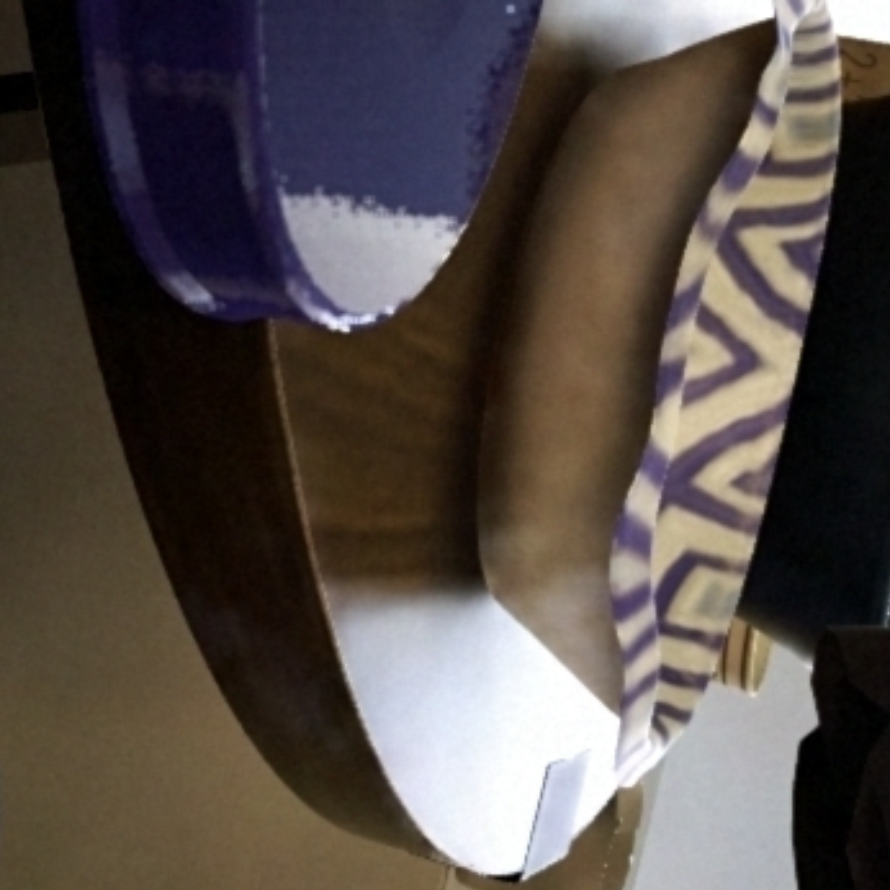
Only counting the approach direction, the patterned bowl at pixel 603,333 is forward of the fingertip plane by 16.8 cm.
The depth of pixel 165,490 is 24.9 cm.
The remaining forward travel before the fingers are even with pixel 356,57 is 9.6 cm.
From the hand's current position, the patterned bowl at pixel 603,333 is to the right.
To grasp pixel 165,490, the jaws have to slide left.
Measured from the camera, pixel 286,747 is 31.1 cm away.
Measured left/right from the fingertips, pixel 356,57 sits 0.5 cm left.
